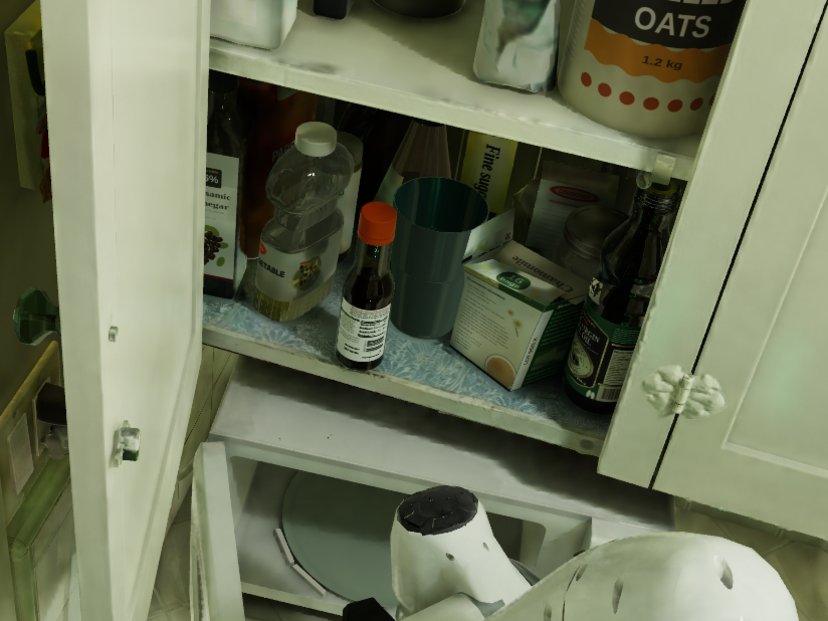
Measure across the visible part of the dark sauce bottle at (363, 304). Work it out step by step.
True span ≈ 4.5 cm
Opposite edges: (340, 301), (390, 308)
Span in pixels = √((390 - 340)² + (308 - 301)²) = 50 px
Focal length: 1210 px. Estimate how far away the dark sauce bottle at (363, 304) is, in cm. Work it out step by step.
Depth = focal length × true span / span in pixels = 1210 × 4.5 / 50 = 108.9 cm
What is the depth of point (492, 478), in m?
1.156
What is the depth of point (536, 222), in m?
1.190
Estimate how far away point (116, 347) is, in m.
0.650
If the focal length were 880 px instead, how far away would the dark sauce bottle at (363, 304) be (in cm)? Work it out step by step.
Depth = focal length × true span / span in pixels = 880 × 4.5 / 50 = 79.2 cm
